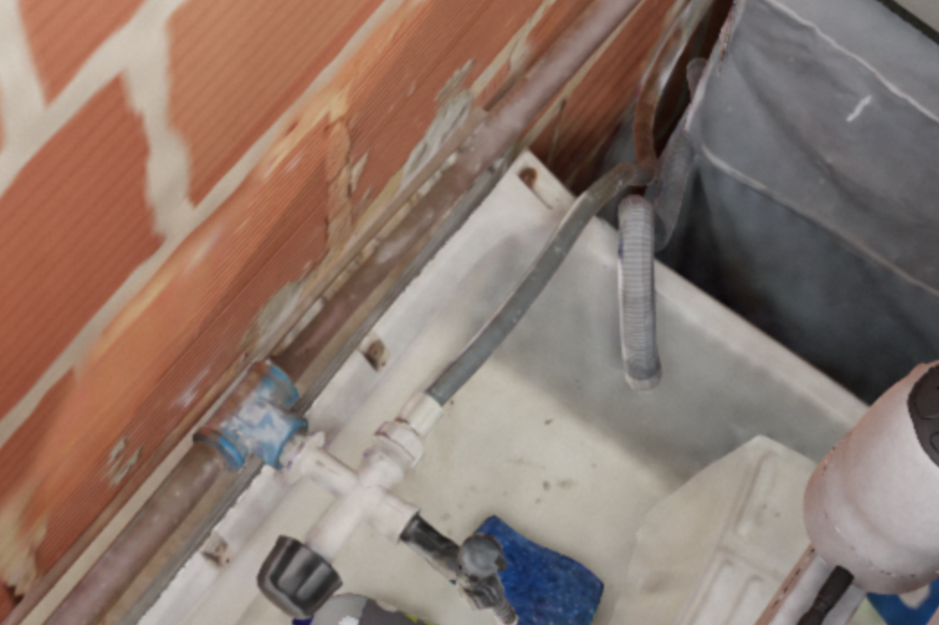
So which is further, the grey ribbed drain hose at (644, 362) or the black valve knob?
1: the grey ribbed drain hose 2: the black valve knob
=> 1
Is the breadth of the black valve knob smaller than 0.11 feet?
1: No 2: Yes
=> 1
